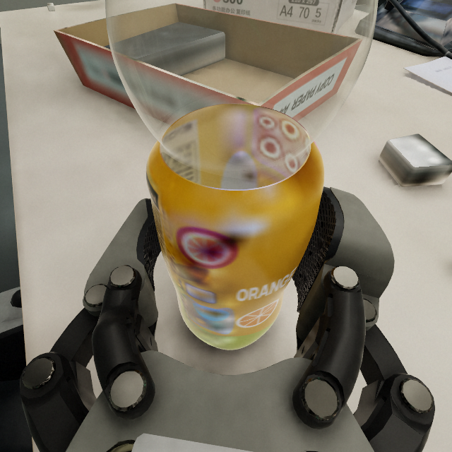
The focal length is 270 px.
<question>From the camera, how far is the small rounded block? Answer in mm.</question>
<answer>250 mm.</answer>
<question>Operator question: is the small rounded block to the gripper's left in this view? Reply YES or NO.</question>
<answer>NO.</answer>
